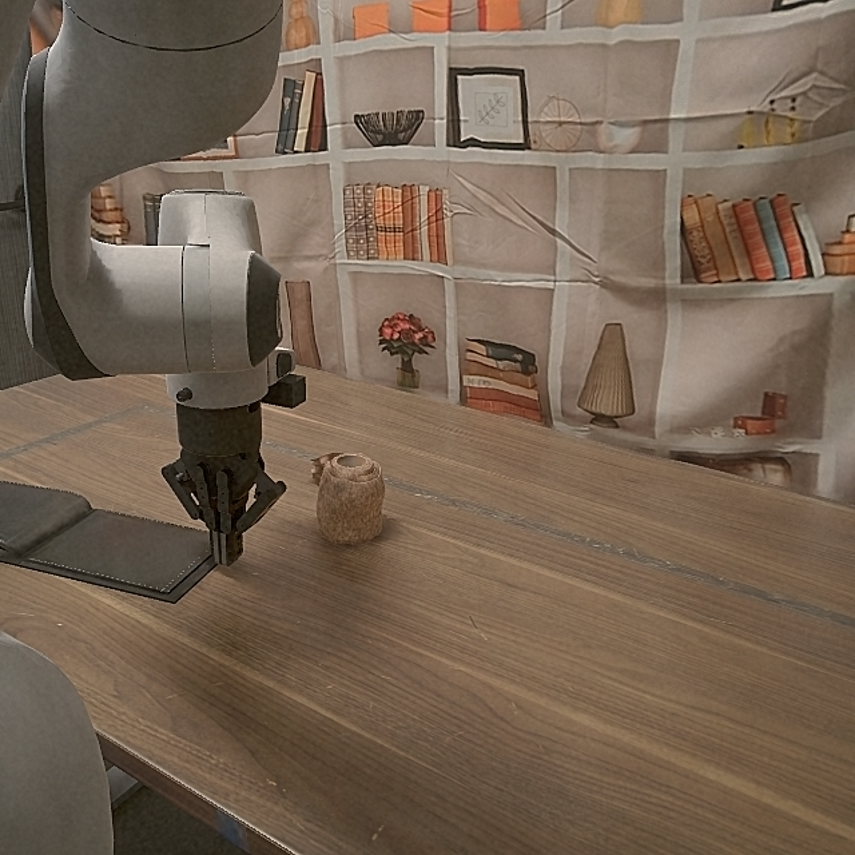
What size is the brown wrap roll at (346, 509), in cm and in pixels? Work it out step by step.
Physical span ≈ 9.5 cm
Endpoints: (346, 453), (346, 543)
Span in the image = 543 - 453 = 90 px
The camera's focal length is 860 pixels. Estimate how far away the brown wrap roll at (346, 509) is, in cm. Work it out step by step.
Depth = focal length · physical span / span in the image = 860 · 9.5 / 90 = 90.8 cm
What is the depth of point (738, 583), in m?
0.845
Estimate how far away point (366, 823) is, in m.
0.560
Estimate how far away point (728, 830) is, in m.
0.564
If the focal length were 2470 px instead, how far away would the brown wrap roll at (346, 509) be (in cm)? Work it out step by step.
Depth = focal length · physical span / span in the image = 2470 · 9.5 / 90 = 260.7 cm
